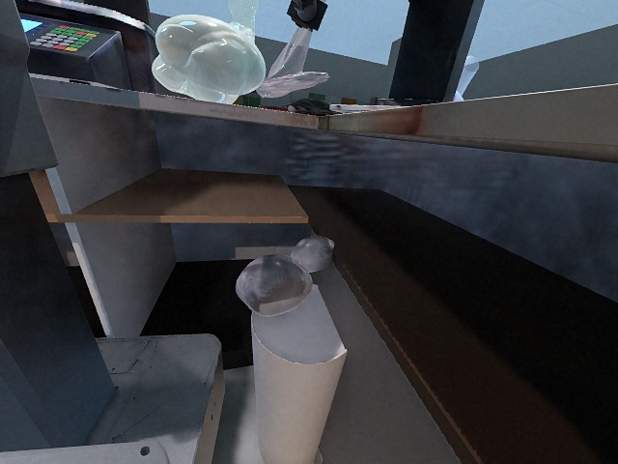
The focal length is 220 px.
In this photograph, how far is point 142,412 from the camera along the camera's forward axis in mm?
430

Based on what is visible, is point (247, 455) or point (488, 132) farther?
point (247, 455)

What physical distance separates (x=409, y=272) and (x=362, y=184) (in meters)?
0.796

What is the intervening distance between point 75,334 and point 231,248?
32.99 inches

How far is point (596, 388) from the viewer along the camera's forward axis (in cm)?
22.6

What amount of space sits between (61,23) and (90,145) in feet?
0.772

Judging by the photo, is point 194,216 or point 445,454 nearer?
point 445,454

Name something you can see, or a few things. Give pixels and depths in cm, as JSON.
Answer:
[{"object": "translucent grey bag", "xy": [286, 277], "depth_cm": 38.4}, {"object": "weighing scale", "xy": [79, 7], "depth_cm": 46.0}]

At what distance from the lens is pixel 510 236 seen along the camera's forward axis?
0.662m

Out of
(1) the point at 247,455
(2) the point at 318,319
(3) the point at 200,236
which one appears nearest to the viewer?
(2) the point at 318,319

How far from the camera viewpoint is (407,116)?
0.219 m

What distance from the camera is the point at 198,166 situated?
990 millimetres

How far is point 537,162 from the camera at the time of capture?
599 mm

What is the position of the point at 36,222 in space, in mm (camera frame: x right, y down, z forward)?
(-357, -12, 291)

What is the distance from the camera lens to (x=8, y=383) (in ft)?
0.898

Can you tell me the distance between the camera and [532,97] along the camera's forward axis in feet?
0.408

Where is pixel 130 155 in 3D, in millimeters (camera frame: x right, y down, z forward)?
(-560, -241, 699)

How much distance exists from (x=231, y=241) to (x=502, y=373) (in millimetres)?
1127
